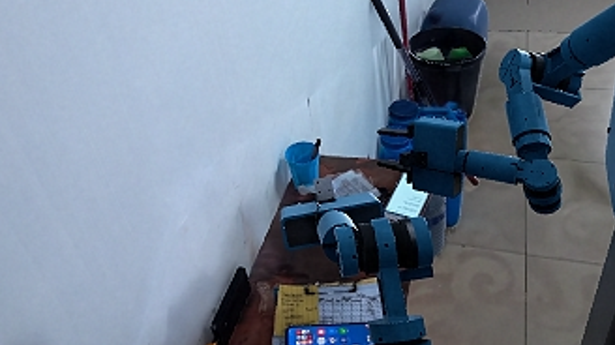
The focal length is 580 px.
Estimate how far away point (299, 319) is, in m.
1.002
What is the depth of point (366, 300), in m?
1.019
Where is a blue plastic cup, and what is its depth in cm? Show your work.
Position in the image: (297, 165)
Opposite edges: (298, 142), (309, 185)
Span in pixels = √((309 − 298)² + (185 − 142)²) = 44 px
Physical span ≈ 9.6 cm
Distance = focal length × physical span ÷ span in pixels = 580 × 9.6 ÷ 44 = 126.5 cm
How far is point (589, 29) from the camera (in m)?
1.038
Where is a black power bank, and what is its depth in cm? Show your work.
Position in the image: (239, 293)
Opposite edges: (218, 337), (246, 271)
Span in pixels = √((246 − 218)² + (337 − 271)²) = 72 px
Physical span ≈ 13.1 cm
Distance = focal length × physical span ÷ span in pixels = 580 × 13.1 ÷ 72 = 105.5 cm
